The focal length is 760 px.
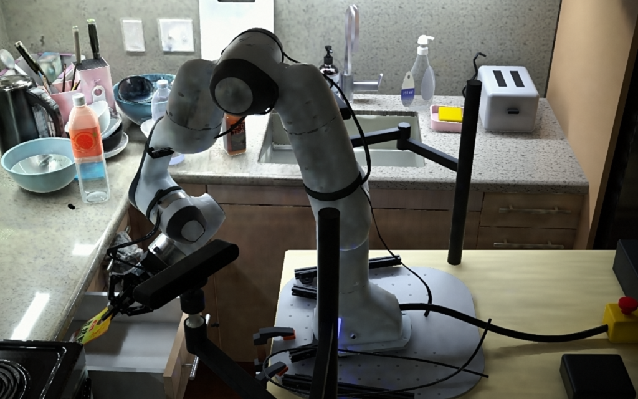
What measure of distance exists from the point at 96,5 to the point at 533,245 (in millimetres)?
1654

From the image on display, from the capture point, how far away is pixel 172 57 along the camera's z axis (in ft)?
8.809

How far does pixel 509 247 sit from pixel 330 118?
3.573 ft

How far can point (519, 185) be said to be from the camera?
2185mm

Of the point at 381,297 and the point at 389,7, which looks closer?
the point at 381,297

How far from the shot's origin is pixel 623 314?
164.7 centimetres

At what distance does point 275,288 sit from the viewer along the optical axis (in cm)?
245.5

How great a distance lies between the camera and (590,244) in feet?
7.164

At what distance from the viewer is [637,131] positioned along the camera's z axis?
1.952 metres

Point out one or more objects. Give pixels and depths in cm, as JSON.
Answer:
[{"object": "food packet", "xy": [96, 328], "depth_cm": 165.4}, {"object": "clear plastic bottle", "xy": [88, 132], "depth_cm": 196.9}, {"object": "white toaster", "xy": [508, 88], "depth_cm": 241.7}, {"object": "light blue bowl", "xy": [70, 171], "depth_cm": 208.7}]

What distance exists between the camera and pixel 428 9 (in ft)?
8.380

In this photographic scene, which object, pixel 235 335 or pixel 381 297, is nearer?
pixel 381 297

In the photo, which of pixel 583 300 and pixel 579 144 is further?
pixel 579 144

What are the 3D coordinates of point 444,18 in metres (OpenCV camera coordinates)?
(0.426, -0.614, 2.568)

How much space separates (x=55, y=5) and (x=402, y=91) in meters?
1.230

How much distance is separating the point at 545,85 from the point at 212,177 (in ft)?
4.104

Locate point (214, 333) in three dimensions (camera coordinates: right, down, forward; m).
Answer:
(-0.355, 0.457, 2.574)

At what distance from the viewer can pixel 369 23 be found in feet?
8.495
